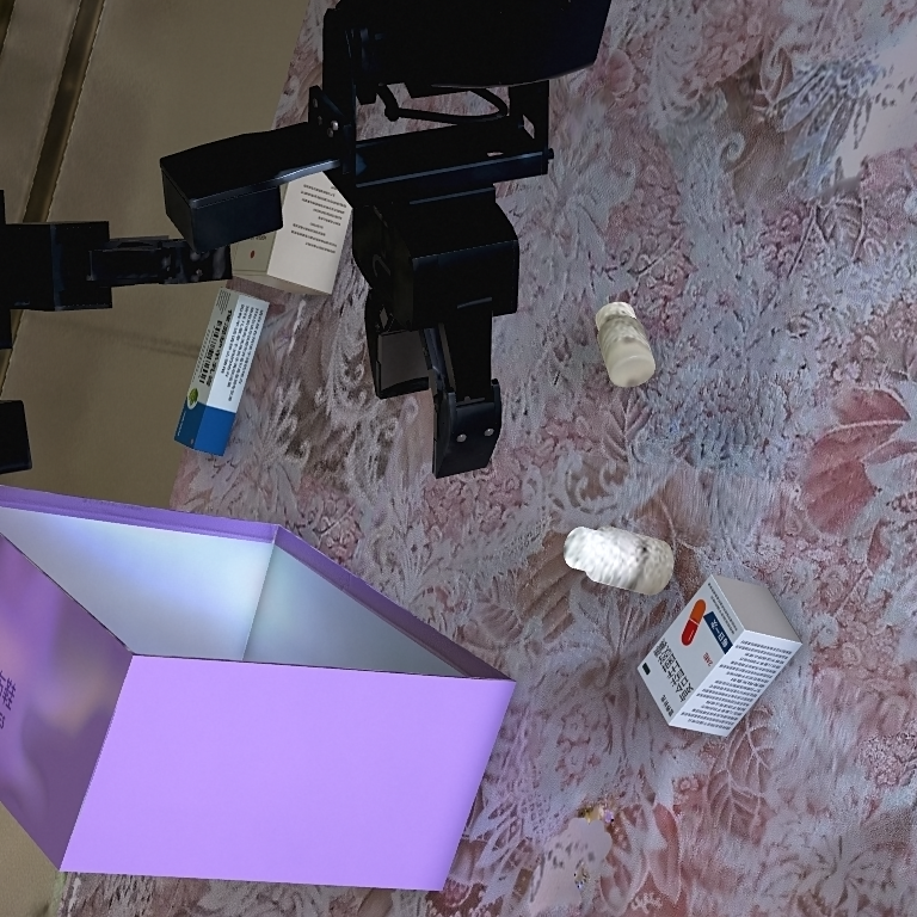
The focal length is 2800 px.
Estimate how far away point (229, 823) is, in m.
1.489
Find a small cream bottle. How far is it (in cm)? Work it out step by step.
Pixel: (621, 320)
Endpoints: (610, 303), (637, 385)
Span in the image = √((637 − 610)² + (385 − 303)²) = 86 px
Actual span ≈ 4.8 cm
Distance from the camera = focal length × actual span / span in the image = 2800 × 4.8 / 86 = 156.3 cm
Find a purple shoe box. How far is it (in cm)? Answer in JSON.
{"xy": [143, 697], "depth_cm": 143.8}
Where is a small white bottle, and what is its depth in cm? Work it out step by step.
Pixel: (605, 558)
Endpoints: (564, 543), (672, 572)
Span in the image = √((672 − 564)² + (572 − 543)²) = 112 px
Actual span ≈ 5.9 cm
Distance from the camera = focal length × actual span / span in the image = 2800 × 5.9 / 112 = 147.5 cm
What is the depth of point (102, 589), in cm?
174.6
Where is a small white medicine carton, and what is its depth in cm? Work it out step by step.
Pixel: (726, 657)
Endpoints: (666, 719), (771, 591)
Span in the image = √((771 − 666)² + (719 − 591)²) = 166 px
Actual span ≈ 8.4 cm
Distance from the camera = focal length × actual span / span in the image = 2800 × 8.4 / 166 = 141.7 cm
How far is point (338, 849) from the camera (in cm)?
152.9
